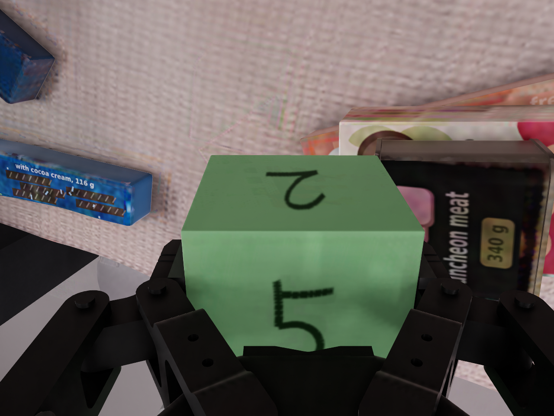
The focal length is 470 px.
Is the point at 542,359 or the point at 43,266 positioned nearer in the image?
the point at 542,359

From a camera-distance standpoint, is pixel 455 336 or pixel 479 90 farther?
pixel 479 90

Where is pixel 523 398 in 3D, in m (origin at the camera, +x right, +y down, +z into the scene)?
(0.064, 0.049, 0.123)

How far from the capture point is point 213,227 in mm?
135

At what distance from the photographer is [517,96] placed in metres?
0.31

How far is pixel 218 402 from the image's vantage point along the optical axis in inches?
3.44

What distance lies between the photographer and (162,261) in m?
0.16

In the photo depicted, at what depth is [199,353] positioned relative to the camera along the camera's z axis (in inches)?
4.05

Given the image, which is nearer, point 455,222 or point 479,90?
point 455,222

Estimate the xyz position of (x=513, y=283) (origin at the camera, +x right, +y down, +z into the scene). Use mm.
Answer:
(129, 41, 259)

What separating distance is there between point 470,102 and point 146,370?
1600 millimetres

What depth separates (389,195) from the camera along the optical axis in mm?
157

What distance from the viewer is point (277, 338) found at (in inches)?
5.87

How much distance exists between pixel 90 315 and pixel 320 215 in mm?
69

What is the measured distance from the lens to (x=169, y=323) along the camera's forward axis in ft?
0.37

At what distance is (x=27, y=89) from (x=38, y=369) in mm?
434

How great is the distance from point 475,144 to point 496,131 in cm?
2.3
